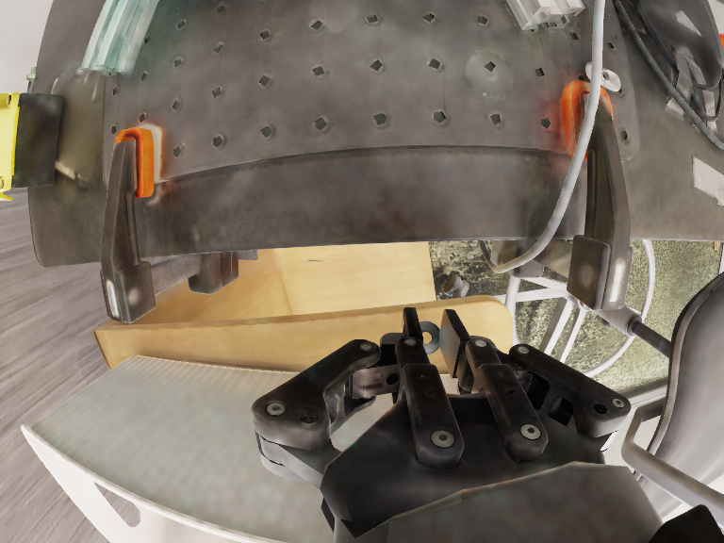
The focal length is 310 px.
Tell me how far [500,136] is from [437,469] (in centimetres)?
12.7

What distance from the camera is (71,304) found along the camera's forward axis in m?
0.367

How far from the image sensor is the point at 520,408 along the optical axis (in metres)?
0.077

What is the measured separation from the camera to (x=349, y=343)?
121mm

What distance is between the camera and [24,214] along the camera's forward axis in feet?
0.840

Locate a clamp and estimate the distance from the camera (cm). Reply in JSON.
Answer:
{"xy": [123, 302], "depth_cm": 12.1}

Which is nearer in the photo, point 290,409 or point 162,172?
point 290,409

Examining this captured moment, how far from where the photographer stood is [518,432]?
0.068 m

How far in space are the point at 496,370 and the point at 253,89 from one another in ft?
0.505

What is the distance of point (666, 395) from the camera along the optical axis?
0.189 m

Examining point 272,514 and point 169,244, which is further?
point 169,244

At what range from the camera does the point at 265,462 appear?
0.084 metres

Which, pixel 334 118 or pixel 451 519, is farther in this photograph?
pixel 334 118

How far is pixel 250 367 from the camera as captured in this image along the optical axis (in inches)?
10.19

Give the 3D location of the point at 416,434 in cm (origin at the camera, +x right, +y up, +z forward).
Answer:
(1.4, -4.2, 7.3)

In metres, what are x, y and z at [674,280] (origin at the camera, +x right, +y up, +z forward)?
(1.325, -0.038, 0.849)

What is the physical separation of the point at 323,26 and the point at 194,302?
0.500 meters

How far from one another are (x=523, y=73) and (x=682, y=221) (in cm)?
14.9
